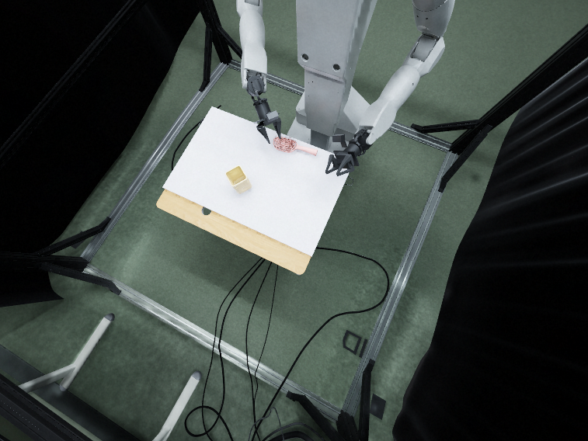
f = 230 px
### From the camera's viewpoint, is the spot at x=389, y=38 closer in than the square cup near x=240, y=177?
no

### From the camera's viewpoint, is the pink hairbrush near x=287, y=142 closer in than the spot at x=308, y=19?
no

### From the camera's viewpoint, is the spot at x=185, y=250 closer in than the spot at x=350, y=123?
no

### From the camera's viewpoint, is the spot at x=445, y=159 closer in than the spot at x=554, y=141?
no

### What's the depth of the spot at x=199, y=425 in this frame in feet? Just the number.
4.7

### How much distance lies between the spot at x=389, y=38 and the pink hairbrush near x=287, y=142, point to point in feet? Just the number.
5.8

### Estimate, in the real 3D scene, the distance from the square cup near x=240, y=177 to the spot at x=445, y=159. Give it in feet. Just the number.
5.1

